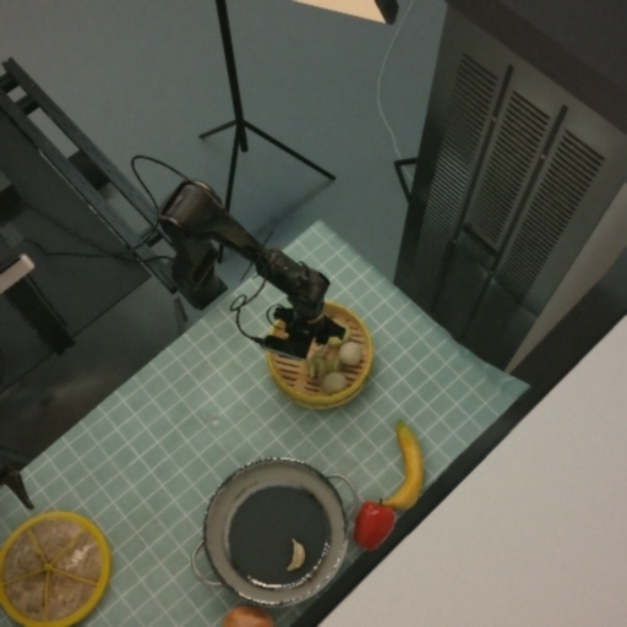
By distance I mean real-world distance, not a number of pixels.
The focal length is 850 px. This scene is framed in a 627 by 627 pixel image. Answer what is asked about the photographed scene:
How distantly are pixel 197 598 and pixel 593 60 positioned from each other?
1.181 metres

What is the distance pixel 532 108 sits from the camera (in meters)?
1.393

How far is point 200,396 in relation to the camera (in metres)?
1.785

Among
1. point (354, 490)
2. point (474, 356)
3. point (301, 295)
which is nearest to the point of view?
point (301, 295)

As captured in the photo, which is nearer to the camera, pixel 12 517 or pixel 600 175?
pixel 600 175

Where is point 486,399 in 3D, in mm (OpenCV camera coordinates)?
(362, 180, 1773)

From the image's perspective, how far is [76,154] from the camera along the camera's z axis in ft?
8.982

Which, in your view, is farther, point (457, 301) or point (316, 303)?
point (457, 301)

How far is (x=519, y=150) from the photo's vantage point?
4.915 ft

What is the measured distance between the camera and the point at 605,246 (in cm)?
200.3

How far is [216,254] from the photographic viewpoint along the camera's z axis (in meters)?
1.769

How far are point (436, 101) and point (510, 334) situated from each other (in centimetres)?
68.8

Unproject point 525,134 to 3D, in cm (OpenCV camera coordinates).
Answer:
(36.4, -30.7, 145.3)

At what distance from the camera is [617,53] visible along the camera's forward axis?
1.246m

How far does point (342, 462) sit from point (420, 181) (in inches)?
24.75

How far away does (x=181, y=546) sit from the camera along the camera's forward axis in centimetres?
166.7

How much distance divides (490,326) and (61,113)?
117.0 cm

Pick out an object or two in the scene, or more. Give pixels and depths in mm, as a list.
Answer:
- round bun (331, 387): 1724 mm
- yellow banana (408, 501): 1670 mm
- silver pot (293, 503): 1696 mm
- red bell pepper (377, 524): 1612 mm
- yellow-rimmed bamboo steamer (314, 402): 1739 mm
